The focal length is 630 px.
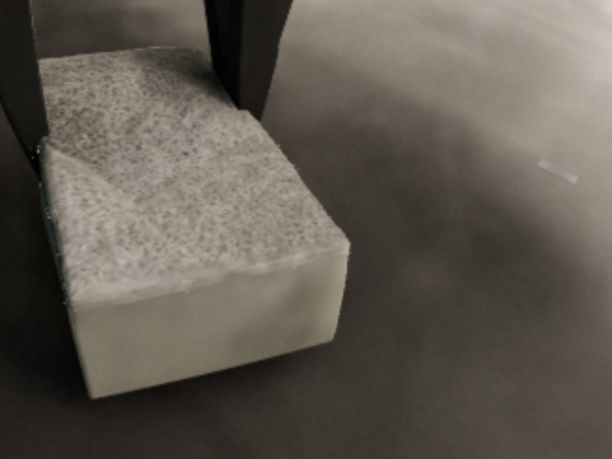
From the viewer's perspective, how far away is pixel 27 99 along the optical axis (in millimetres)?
141

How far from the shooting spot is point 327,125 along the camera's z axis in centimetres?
23.4

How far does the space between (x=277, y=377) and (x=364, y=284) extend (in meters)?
0.04

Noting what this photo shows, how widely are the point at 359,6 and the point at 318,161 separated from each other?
17.2 cm

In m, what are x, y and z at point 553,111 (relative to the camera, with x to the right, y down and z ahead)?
(0.117, -0.054, 0.278)

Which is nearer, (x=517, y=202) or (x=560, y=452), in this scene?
(x=560, y=452)

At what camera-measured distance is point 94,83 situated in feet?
0.55

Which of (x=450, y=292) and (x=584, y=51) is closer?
(x=450, y=292)

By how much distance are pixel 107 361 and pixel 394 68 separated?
0.697 ft

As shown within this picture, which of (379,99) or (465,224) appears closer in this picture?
(465,224)

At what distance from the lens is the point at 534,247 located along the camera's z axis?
7.61 inches

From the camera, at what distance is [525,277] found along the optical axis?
18.2cm

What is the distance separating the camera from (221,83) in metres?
0.18

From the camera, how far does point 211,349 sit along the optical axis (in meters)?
0.13

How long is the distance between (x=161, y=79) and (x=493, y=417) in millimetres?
126

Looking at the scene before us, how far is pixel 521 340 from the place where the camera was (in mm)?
163

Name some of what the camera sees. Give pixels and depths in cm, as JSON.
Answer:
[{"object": "white sponge", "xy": [174, 250], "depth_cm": 12.0}]

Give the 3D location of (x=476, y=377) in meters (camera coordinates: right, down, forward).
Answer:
(0.042, 0.038, 0.151)
